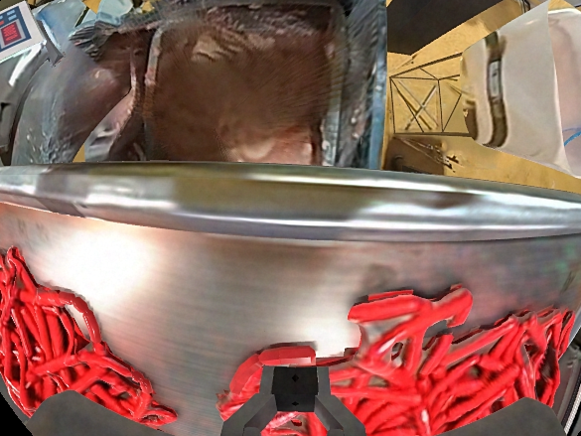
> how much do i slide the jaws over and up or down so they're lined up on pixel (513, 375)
right by 23.6 cm, down by 12.7 cm
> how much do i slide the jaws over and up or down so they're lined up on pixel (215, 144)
left by 14.5 cm, up by 8.9 cm
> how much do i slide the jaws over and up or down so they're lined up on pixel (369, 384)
right by 6.7 cm, down by 11.8 cm
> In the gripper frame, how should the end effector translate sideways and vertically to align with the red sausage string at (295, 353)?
left by 0.3 cm, down by 5.9 cm
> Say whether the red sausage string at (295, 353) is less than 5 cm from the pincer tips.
no
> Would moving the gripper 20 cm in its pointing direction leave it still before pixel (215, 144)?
yes
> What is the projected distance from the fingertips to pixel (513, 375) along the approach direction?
roughly 2.5 cm
